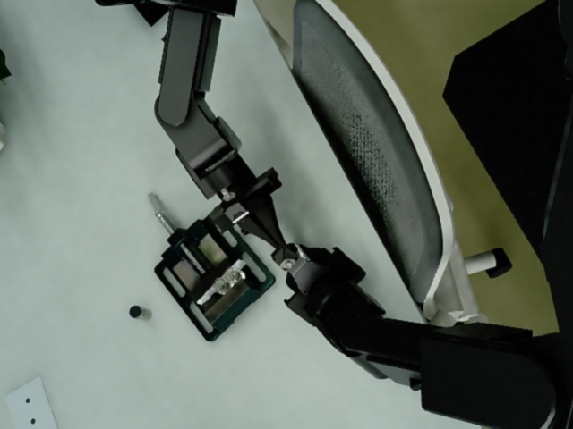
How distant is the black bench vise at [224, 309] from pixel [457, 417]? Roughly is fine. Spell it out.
forty-five centimetres
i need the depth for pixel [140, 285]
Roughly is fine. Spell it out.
one hundred thirty-eight centimetres
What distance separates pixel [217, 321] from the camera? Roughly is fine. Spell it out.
one hundred twenty-eight centimetres
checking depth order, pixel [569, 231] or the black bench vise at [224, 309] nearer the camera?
pixel [569, 231]
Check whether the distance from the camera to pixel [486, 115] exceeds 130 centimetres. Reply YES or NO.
YES
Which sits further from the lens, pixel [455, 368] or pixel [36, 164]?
pixel [36, 164]
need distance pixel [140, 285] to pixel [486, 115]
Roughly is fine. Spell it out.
seventy-eight centimetres
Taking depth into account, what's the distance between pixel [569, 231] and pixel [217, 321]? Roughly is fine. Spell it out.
fifty-nine centimetres
